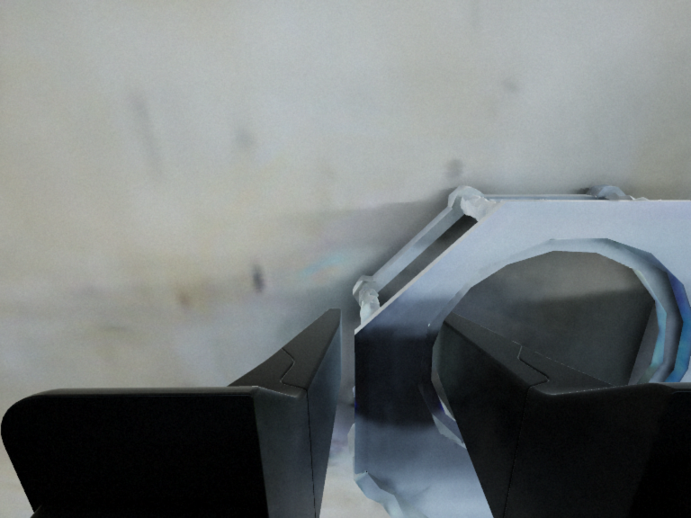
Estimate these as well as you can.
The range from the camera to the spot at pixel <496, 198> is 0.10 metres.
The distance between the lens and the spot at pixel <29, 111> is 0.10 metres.
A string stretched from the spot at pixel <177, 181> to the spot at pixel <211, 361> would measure 0.07 metres.
